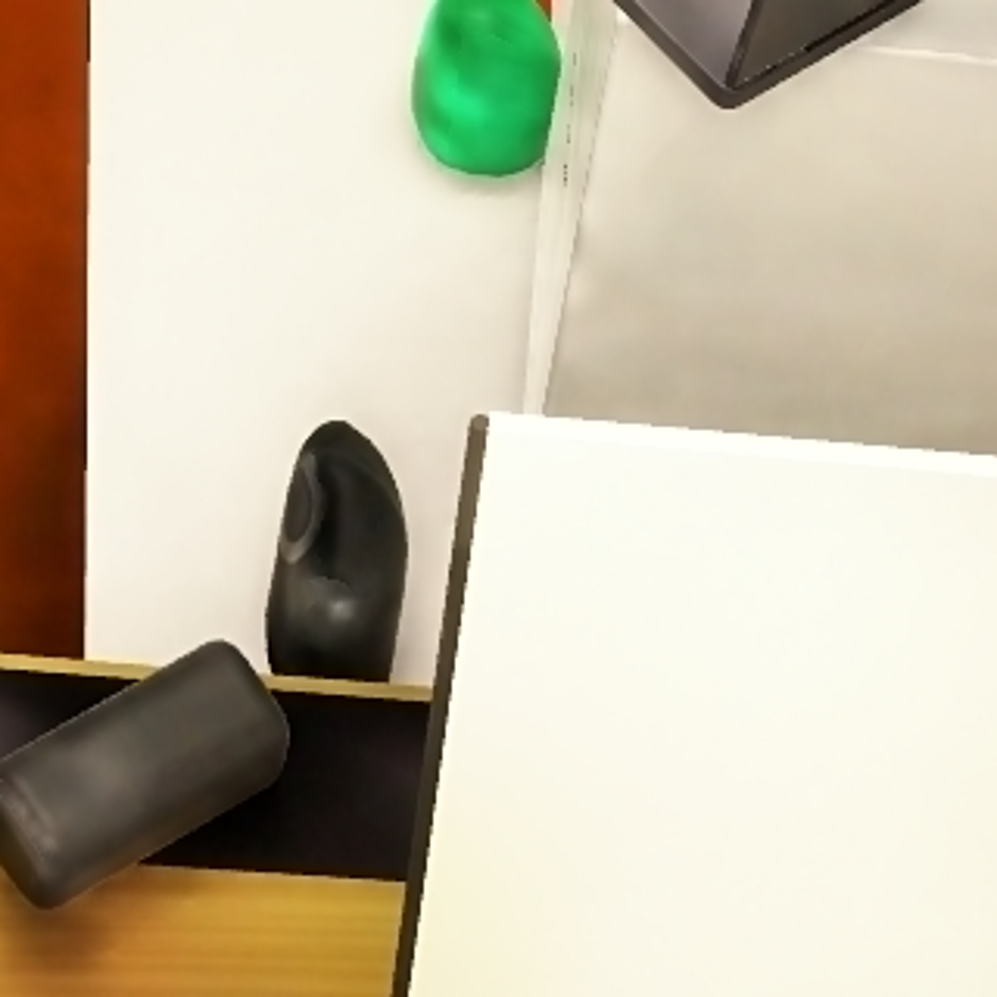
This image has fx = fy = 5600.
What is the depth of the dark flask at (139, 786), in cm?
234.8
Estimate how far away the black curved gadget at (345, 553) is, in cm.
258.8
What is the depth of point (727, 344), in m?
2.43
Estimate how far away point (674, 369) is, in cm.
244.8
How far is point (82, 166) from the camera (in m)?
3.55
